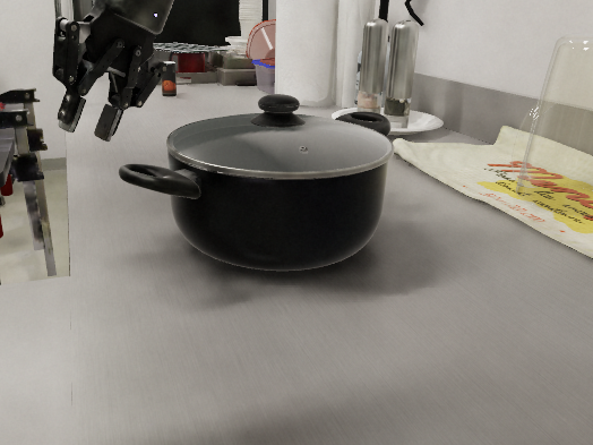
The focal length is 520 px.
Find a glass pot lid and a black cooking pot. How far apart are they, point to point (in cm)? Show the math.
Glass pot lid: pixel (299, 143), depth ≈ 51.0 cm
Black cooking pot: pixel (294, 219), depth ≈ 48.1 cm
Offset in the image plane ≈ 7.2 cm
Depth offset = 51.0 - 48.1 = 2.9 cm
Total distance = √(offset in the image plane² + depth offset²) = √(7.2² + 2.9²) = 7.8 cm
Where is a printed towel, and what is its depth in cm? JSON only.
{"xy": [466, 162], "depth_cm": 85.9}
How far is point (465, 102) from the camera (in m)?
1.051
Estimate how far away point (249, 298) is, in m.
0.477
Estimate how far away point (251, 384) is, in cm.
37.1
